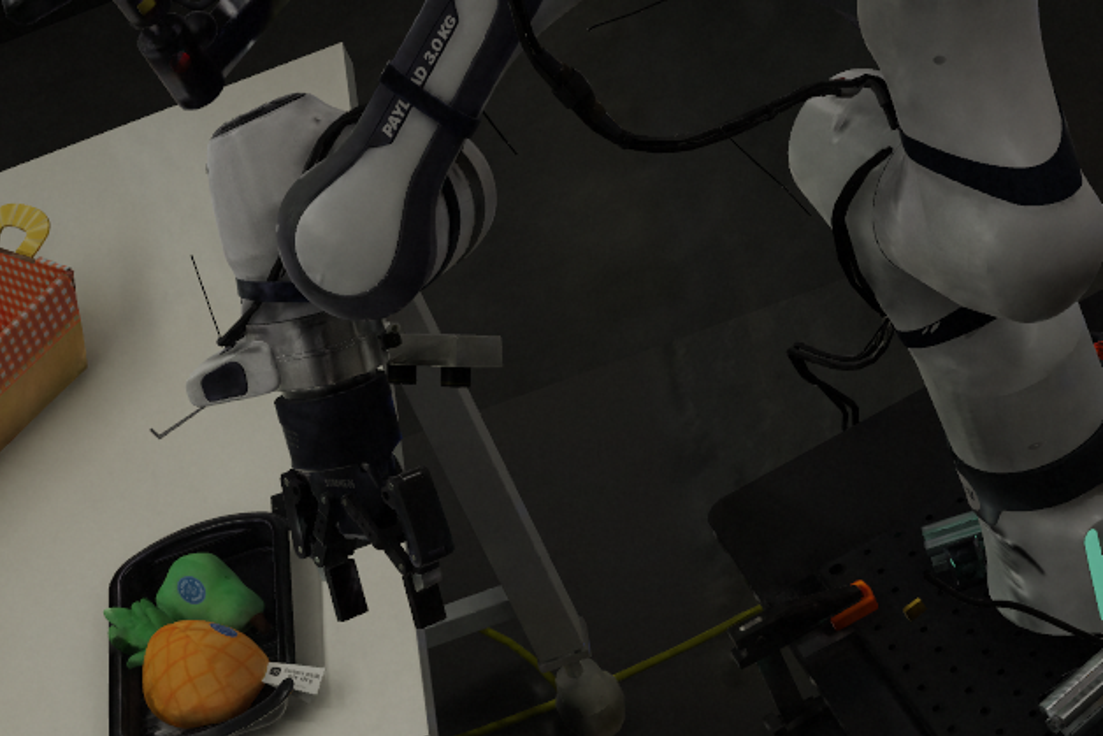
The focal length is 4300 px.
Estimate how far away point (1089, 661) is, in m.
2.871
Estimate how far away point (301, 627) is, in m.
3.300
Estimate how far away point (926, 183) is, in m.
2.639
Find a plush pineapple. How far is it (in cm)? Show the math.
Position in the image: (216, 689)
Opposite edges: (183, 728), (220, 625)
Size in the image = sqrt((220 - 183)**2 + (728 - 625)**2) = 109 px
Real size ~ 8.2 cm
Distance from the camera = focal length * real size / size in the image = 4300 * 8.2 / 109 = 323.5 cm
